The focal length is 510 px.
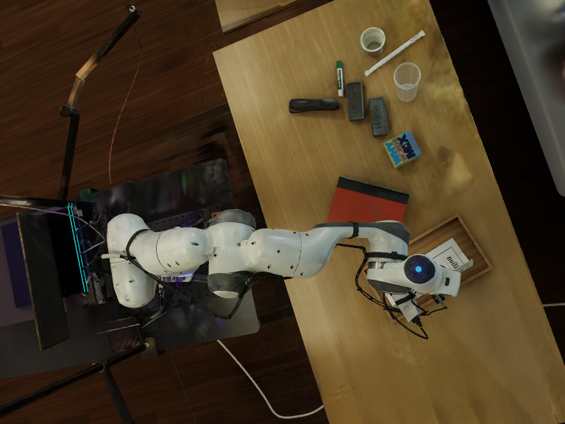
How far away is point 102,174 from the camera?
9.191 feet

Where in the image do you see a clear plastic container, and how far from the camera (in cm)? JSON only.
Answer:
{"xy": [405, 90], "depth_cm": 155.4}

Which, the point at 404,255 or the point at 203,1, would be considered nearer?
the point at 404,255

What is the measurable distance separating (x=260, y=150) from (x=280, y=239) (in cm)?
70.9

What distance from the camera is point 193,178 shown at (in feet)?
5.827

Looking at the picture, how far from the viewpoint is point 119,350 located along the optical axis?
1791 mm

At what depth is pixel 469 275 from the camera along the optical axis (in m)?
1.632

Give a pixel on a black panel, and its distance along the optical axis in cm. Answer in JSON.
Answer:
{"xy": [45, 249], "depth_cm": 166.6}

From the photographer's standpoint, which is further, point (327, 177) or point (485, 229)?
point (327, 177)

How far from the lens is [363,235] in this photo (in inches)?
50.13

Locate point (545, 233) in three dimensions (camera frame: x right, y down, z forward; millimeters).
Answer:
(1164, 96, 2275)

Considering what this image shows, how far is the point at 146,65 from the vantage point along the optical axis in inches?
108.69

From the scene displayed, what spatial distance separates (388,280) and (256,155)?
75.9cm

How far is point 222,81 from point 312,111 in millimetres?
353

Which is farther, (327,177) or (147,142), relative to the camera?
(147,142)

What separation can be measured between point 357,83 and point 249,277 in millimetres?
860

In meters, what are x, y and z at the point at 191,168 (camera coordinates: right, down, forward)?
(-0.314, -0.149, 1.778)

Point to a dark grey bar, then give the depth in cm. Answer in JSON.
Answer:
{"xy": [356, 104], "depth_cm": 171.9}

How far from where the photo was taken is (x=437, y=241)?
165.9 cm

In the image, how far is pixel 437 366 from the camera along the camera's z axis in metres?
1.651
